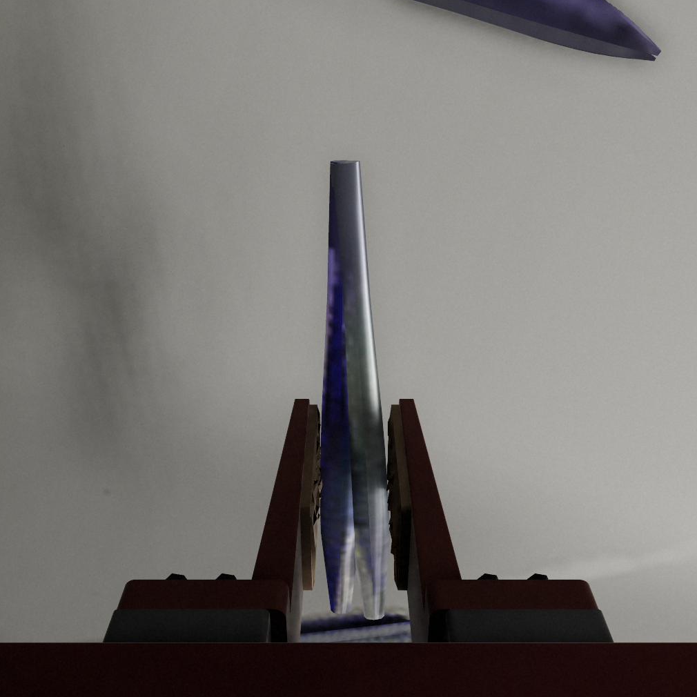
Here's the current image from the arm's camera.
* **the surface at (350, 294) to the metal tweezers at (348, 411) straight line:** 0.029 meters
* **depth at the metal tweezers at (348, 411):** 0.172 meters
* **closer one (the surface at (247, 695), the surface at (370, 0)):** the surface at (247, 695)
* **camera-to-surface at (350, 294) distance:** 0.159 meters
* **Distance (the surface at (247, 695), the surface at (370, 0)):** 0.159 meters
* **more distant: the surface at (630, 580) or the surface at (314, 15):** the surface at (630, 580)
